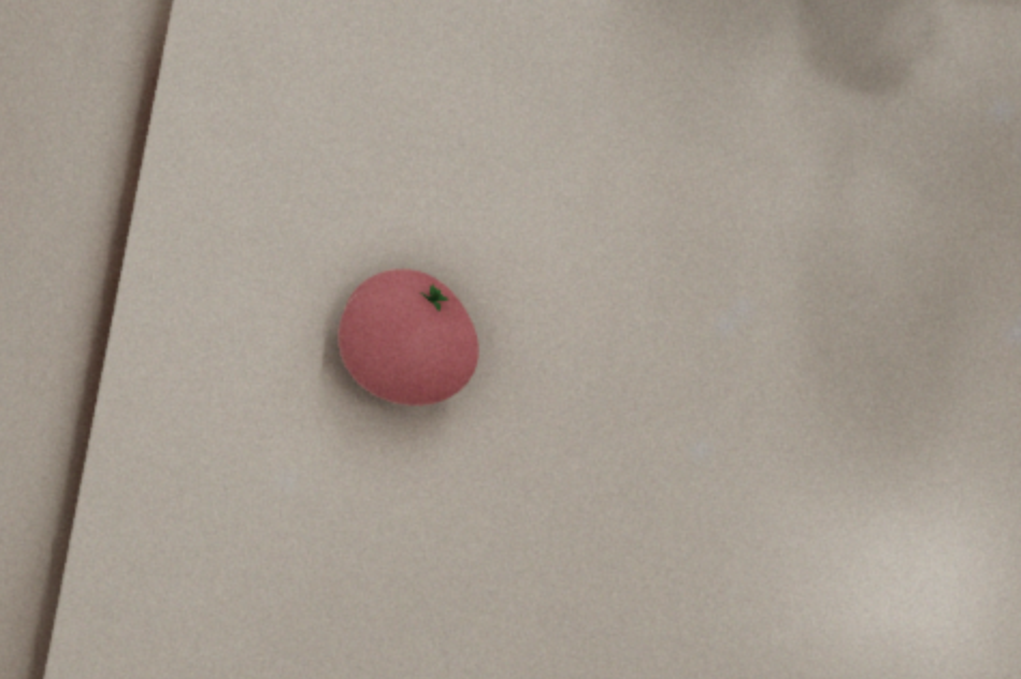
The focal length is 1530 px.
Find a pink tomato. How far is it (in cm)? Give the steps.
Pixel: (411, 329)
Endpoints: (355, 288), (458, 391)
Size in the image = sqrt((458 - 355)^2 + (391 - 288)^2) = 146 px
Real size ≈ 7.1 cm
Depth = focal length * real size / size in the image = 1530 * 7.1 / 146 = 74.4 cm
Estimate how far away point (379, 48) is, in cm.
78.8
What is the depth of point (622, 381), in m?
0.751
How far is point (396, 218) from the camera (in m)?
0.772
